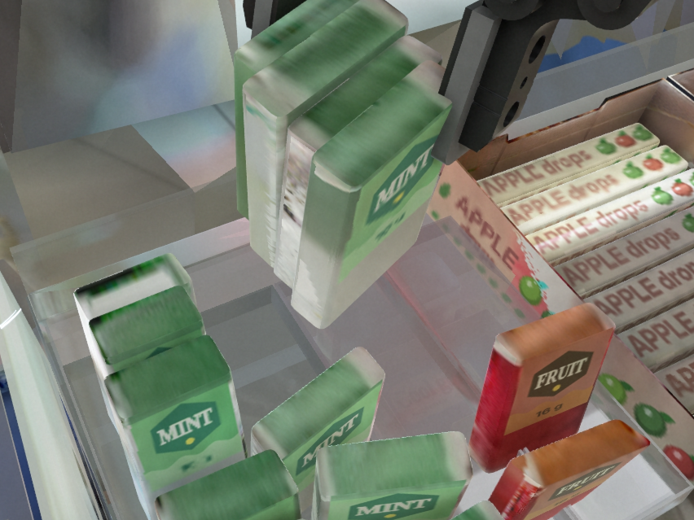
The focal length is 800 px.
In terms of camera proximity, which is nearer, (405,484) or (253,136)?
(253,136)

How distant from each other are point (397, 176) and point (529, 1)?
0.045 metres

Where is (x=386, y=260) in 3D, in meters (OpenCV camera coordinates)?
(0.010, 0.000, 0.213)

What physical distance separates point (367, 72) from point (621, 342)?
145 mm

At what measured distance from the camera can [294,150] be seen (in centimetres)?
16.9

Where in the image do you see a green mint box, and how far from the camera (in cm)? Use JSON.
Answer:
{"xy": [356, 216], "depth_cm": 16.9}

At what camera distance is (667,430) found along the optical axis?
10.41 inches

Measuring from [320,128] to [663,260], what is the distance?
211 mm

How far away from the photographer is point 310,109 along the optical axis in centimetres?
17.0

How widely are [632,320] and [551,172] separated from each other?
8.2 centimetres

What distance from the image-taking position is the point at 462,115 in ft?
0.565

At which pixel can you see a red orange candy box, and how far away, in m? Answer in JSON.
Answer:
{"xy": [586, 469], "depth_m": 0.209}

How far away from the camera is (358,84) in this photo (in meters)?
0.174

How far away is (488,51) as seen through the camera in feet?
0.538

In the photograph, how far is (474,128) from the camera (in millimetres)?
176

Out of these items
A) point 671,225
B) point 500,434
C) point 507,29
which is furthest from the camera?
point 671,225

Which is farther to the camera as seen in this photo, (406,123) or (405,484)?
(405,484)

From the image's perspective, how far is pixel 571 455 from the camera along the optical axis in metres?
0.210

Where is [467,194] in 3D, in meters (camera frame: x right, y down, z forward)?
(0.049, -0.027, 0.326)
